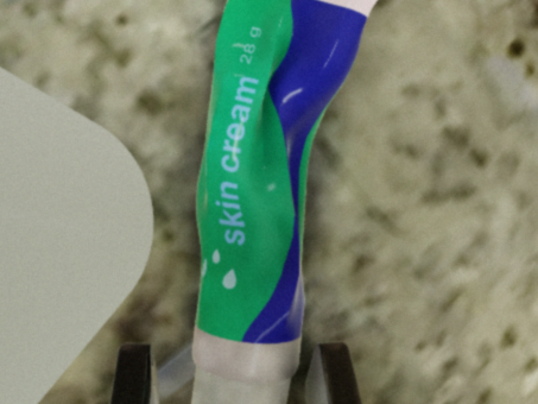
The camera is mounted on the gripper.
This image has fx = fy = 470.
**With 0.6 inches more along my pointing direction, would I still be short of the green tube seen at column 277, row 75? (yes/no)**
yes

**In the camera on the hand, the green tube seen at column 277, row 75 is how much up or down from the gripper center line?**
2.2 inches up in the tool frame.

**Along the gripper's axis, how far is the surface at column 449, row 363 ahead of the jaws?**
0.3 inches more.

**After going 1 inch forward, am I still short of the surface at column 517, row 156? (yes/no)**
yes

